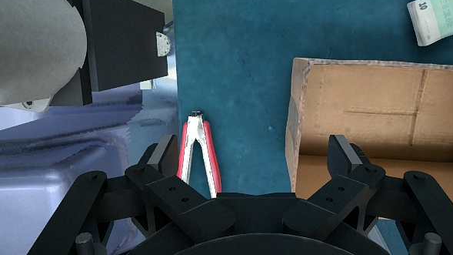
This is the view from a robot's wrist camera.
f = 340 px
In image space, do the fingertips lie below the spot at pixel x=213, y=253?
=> No.
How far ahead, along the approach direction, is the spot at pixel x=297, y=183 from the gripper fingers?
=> Looks like 0.132 m.
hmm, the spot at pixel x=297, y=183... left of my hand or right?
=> right
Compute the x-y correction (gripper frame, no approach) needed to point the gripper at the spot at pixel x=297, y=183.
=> The gripper should go 0.050 m right and 0.106 m down.
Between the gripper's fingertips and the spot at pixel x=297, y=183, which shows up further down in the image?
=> The spot at pixel x=297, y=183 is further down in the image.
